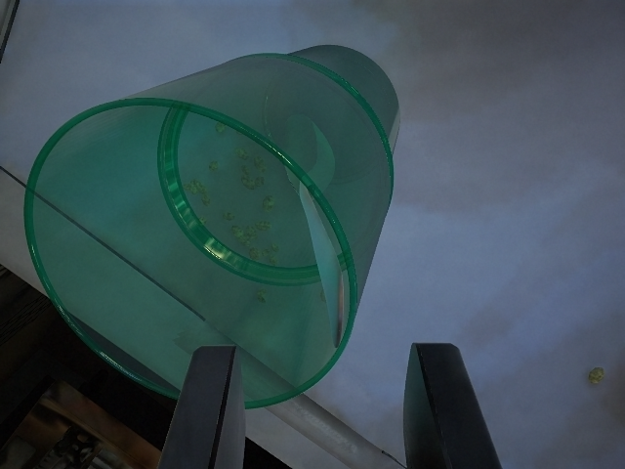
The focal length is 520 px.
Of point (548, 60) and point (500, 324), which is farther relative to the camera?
point (500, 324)

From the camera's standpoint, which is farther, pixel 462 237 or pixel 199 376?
pixel 462 237

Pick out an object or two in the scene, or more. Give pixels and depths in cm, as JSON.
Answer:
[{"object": "spoon", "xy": [321, 244], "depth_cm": 12.7}]

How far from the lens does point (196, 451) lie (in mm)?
62

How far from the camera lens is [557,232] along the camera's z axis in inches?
9.37

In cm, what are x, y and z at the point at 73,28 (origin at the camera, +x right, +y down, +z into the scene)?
(-11.8, -10.2, 25.8)

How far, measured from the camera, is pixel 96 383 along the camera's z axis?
180.1cm

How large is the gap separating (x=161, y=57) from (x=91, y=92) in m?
0.05

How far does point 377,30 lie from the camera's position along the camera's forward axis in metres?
0.22

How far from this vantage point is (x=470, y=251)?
0.834 feet

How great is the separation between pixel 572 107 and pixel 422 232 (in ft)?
0.28

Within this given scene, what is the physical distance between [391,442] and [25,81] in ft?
1.02

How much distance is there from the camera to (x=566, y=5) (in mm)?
194

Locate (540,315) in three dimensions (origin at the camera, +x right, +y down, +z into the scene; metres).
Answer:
(0.115, 0.041, 0.262)

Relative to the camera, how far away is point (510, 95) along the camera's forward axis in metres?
0.21

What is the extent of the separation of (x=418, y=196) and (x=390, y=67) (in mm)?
61

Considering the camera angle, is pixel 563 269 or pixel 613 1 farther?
pixel 563 269

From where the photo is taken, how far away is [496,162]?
0.23 m
